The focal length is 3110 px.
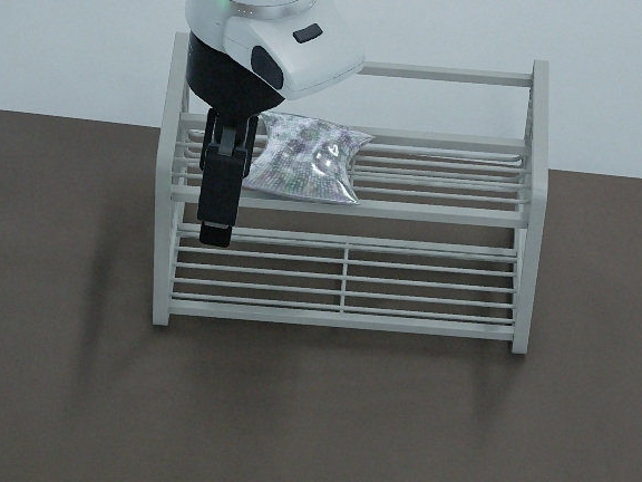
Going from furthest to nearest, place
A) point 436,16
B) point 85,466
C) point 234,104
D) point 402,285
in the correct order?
point 436,16 > point 402,285 > point 85,466 > point 234,104

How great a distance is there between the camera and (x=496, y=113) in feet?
9.32

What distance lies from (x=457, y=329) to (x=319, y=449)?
0.17 m

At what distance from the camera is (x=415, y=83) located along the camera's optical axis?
2.87 m

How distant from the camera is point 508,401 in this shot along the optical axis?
8.401 feet

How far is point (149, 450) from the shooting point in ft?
8.19

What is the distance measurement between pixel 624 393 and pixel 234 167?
0.59 metres

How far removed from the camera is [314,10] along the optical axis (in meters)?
2.06

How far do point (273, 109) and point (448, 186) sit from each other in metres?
0.26

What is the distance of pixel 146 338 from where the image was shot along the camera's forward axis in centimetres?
259.3

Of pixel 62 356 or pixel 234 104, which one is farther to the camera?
pixel 62 356

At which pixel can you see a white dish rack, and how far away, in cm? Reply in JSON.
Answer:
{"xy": [536, 192], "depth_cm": 247.9}

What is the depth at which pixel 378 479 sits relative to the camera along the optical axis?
8.159 feet

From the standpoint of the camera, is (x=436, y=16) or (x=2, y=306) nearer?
(x=2, y=306)

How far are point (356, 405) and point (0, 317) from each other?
310 millimetres

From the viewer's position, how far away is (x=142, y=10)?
115.23 inches

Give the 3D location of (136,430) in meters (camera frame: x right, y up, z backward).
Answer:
(-0.149, -0.153, -2.513)

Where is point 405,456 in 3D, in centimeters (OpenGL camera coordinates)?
(6.8, -17.4, -250.7)
